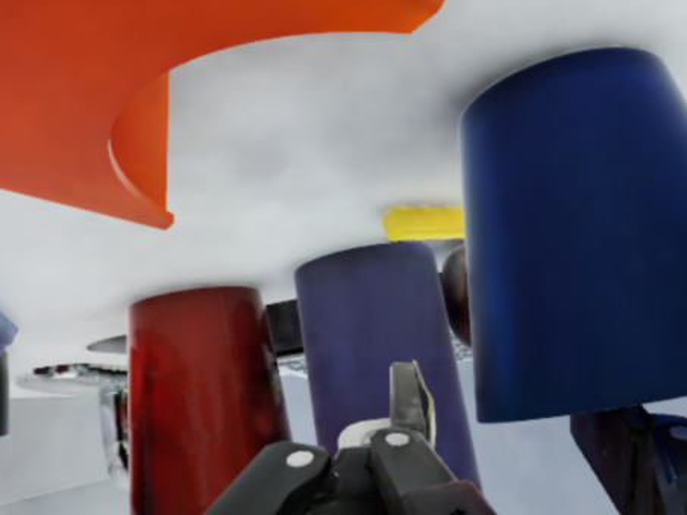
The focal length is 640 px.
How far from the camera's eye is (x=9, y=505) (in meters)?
0.672

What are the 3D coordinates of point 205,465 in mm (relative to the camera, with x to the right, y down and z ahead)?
(-61, 92, 295)

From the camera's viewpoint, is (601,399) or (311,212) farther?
(311,212)

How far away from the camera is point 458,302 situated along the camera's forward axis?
0.314 meters

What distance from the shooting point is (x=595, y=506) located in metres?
1.458

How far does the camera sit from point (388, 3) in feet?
0.189

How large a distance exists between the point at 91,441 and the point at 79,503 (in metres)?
0.068

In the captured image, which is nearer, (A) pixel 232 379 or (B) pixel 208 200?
(B) pixel 208 200

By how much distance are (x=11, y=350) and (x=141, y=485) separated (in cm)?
16.4

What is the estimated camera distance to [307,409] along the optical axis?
164.6cm

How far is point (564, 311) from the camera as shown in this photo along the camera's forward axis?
0.424ft

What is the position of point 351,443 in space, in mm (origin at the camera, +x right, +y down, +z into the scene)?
(2, 38, 133)

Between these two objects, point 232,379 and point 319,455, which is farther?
point 232,379

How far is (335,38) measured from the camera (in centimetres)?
12.8

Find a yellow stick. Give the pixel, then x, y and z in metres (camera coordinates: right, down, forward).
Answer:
[414,227], at (0.027, -0.011, 0.243)

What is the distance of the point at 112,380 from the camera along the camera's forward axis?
557mm

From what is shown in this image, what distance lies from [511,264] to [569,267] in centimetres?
1.4

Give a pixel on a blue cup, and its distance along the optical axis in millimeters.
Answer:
[666, 274], 123 millimeters

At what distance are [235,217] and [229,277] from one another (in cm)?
9.5
